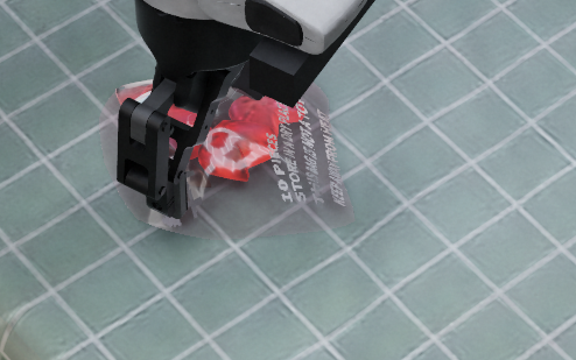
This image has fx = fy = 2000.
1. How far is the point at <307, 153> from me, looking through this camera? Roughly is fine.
I'd say 114 cm.
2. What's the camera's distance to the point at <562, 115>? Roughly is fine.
117 cm.
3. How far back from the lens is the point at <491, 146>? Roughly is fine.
Approximately 116 cm.
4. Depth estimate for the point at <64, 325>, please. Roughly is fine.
108 cm.
